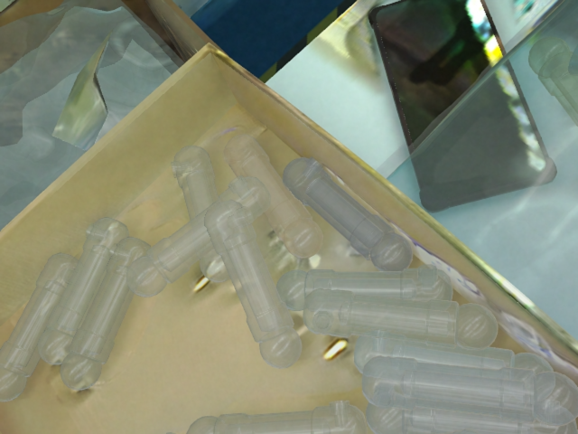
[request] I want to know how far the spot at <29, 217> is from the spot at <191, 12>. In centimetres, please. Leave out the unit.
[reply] 128
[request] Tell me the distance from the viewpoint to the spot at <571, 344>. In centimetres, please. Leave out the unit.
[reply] 25
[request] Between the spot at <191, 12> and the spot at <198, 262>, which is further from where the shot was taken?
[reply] spot at <191, 12>
